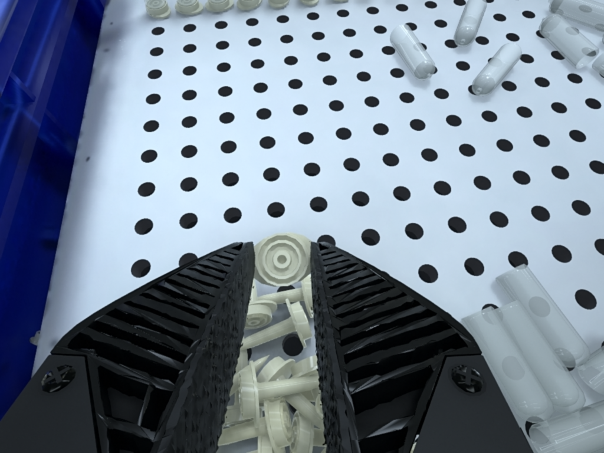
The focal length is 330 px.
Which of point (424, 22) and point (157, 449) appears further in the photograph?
point (424, 22)

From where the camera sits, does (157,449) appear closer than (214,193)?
Yes

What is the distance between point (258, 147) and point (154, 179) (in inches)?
2.55

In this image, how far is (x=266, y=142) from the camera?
0.214 meters

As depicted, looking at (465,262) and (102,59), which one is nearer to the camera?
(465,262)

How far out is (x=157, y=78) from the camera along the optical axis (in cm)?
24.2

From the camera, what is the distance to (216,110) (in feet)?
0.717

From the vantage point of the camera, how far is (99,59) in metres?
0.241

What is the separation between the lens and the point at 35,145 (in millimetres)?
209

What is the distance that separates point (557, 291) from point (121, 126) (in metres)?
0.269

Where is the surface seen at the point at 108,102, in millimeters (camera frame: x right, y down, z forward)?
(-132, -84, 222)

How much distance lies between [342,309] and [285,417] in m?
0.084

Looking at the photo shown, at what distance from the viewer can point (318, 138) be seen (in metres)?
0.207

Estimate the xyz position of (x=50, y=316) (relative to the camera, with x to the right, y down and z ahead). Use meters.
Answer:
(-0.123, 0.044, 0.160)

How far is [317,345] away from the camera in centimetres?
8.1

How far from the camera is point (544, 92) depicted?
22.4cm

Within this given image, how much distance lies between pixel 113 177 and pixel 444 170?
7.81 inches
